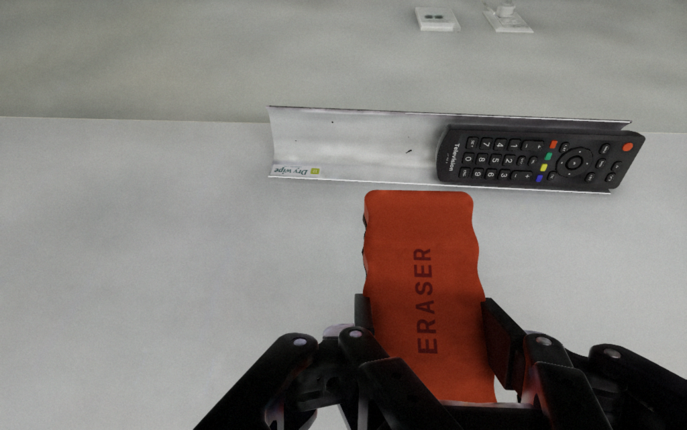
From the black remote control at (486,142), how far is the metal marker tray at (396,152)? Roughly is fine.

8cm

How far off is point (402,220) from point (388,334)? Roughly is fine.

5cm

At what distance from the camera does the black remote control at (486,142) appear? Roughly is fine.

29cm

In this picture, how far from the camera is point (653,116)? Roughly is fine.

46cm

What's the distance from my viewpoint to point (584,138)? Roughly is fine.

28cm

